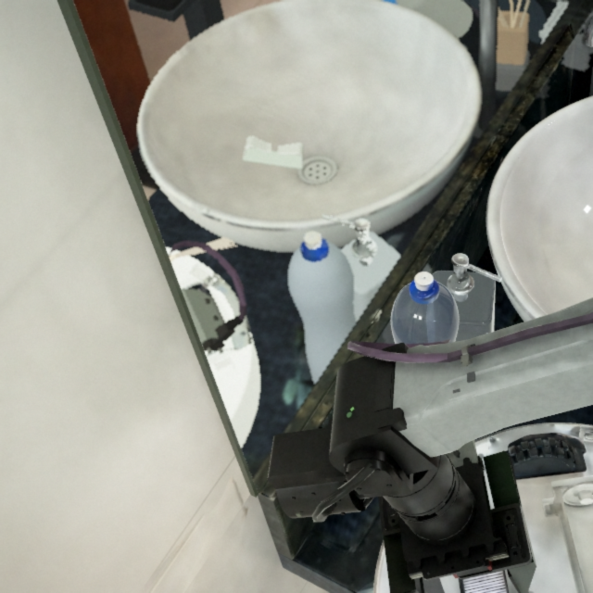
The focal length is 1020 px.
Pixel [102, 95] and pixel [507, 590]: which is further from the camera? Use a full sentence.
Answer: Of pixel [102, 95] and pixel [507, 590], the one with the larger depth is pixel [507, 590].
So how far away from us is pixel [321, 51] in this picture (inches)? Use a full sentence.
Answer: Pixel [321, 51] appears at a camera distance of 29.0 inches.
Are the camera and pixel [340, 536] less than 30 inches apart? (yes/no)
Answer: no
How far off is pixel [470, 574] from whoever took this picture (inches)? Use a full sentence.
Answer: By my estimate, pixel [470, 574] is 31.5 inches from the camera.
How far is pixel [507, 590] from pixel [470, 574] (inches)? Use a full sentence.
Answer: A straight line from pixel [507, 590] to pixel [470, 574] would be 3.9 inches long.
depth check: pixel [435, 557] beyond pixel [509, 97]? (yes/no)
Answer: no
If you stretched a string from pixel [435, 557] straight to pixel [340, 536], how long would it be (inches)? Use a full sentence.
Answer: Going straight from pixel [435, 557] to pixel [340, 536] covers 9.3 inches.
